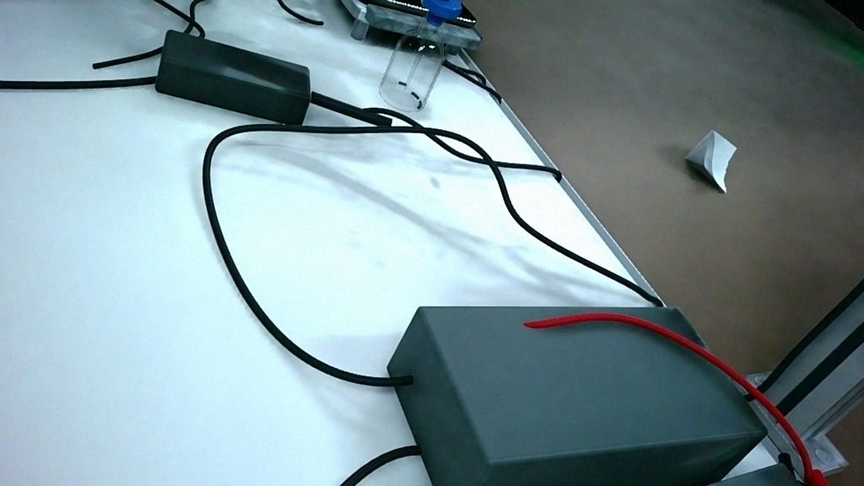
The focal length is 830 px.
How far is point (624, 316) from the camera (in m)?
0.508
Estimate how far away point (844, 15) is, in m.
1.750
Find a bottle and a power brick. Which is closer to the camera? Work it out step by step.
Bottle: at (426, 62), depth ≈ 68.9 cm
Power brick: at (187, 58), depth ≈ 59.5 cm
Depths: 59.5 < 68.9
Closer to the camera: power brick
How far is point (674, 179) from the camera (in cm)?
82.2
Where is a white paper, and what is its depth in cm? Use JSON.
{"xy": [703, 155], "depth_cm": 82.8}
